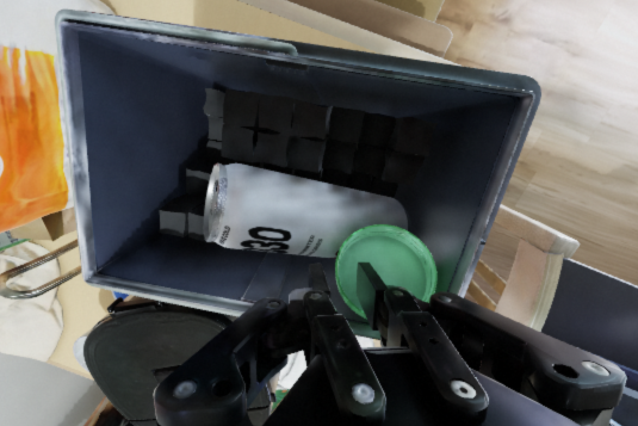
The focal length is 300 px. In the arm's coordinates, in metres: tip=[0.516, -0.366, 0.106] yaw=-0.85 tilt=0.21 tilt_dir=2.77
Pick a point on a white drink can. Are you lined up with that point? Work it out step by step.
White drink can: pixel (280, 216)
Where the gripper would land: (339, 262)
Error right in the image ≈ -0.036 m
Error up in the image ≈ 0.035 m
Image right, in the arm's axes = (cos(yaw), sin(yaw)) = (cos(-0.85), sin(-0.85)) = (0.660, -0.751)
Image up, in the arm's axes = (-sin(yaw), cos(yaw)) = (0.751, 0.660)
Move = error right · image right + error up · image up = -0.036 · (0.660, -0.751) + 0.035 · (0.751, 0.660) = (0.003, 0.050) m
Target = tip + move = (0.516, -0.366) + (0.003, 0.050) = (0.519, -0.316) m
Length of the move = √(0.003² + 0.050²) = 0.050 m
Lined up (within 0.02 m)? 0.050 ≥ 0.02, so no
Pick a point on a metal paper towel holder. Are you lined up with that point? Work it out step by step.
Metal paper towel holder: pixel (38, 291)
Where the gripper would land: (339, 262)
Error right in the image ≈ -0.266 m
Error up in the image ≈ -0.060 m
Image right, in the arm's axes = (cos(yaw), sin(yaw)) = (cos(-0.85), sin(-0.85)) = (0.660, -0.751)
Image up, in the arm's axes = (-sin(yaw), cos(yaw)) = (0.751, 0.660)
Move = error right · image right + error up · image up = -0.266 · (0.660, -0.751) + (-0.060) · (0.751, 0.660) = (-0.221, 0.160) m
Target = tip + move = (0.516, -0.366) + (-0.221, 0.160) = (0.295, -0.206) m
Length of the move = √((-0.221)² + 0.160²) = 0.273 m
Lined up (within 0.02 m)? 0.273 ≥ 0.02, so no
